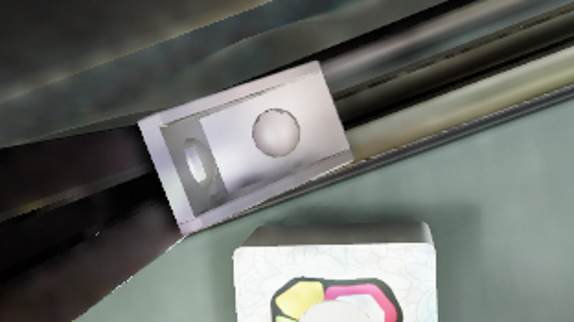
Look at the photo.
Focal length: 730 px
Operator: depth of the point at (89,317)
Use inches. Number only.
Robot: 6
Operator: depth of the point at (120,164)
Use inches. Number only.
Robot: 4
Operator: depth of the point at (339,83)
Use inches. Number only.
Robot: 5
